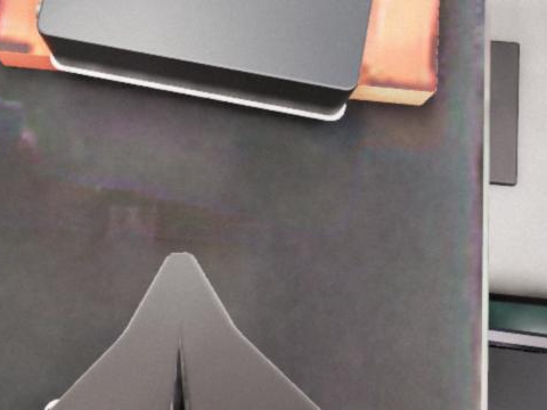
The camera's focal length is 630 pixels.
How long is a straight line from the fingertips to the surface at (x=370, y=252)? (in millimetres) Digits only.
127
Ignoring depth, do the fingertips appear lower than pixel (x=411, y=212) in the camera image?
yes
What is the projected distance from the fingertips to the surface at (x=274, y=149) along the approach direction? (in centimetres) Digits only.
11.3
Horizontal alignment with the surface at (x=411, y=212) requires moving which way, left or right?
right
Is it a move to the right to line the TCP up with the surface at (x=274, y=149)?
yes
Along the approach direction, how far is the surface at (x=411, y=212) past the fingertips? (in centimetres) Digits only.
9.4
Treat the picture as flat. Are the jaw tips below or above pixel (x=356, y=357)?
above
